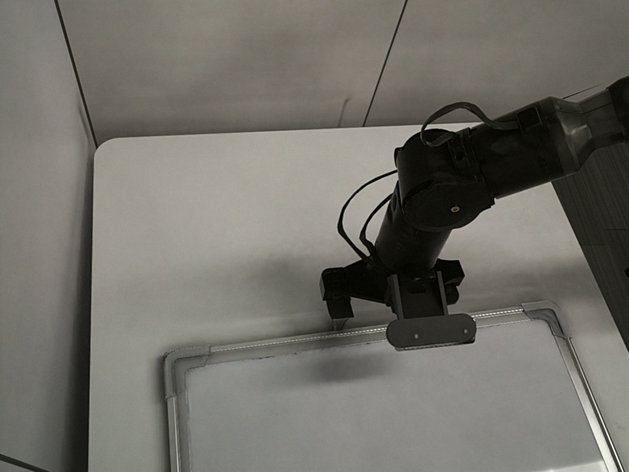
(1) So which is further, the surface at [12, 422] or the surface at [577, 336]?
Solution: The surface at [577, 336] is farther.
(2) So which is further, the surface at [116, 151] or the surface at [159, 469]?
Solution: The surface at [116, 151] is farther.
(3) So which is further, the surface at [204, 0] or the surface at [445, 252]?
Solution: The surface at [445, 252] is farther.
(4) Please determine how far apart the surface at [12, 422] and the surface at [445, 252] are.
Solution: 18.9in or so.
